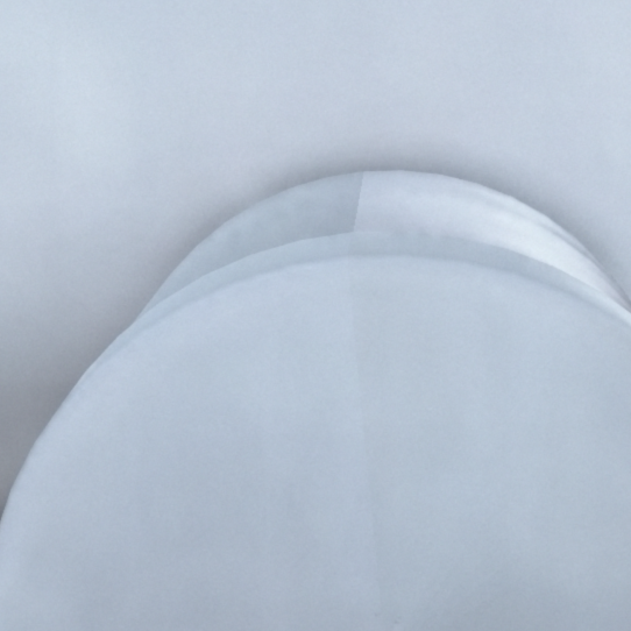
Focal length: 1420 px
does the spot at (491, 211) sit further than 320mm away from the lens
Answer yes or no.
no
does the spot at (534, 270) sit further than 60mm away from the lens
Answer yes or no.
yes
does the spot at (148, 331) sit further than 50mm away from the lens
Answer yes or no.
yes
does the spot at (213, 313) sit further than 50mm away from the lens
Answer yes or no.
yes
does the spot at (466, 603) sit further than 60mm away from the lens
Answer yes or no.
yes
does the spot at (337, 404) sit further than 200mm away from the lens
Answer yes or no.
no
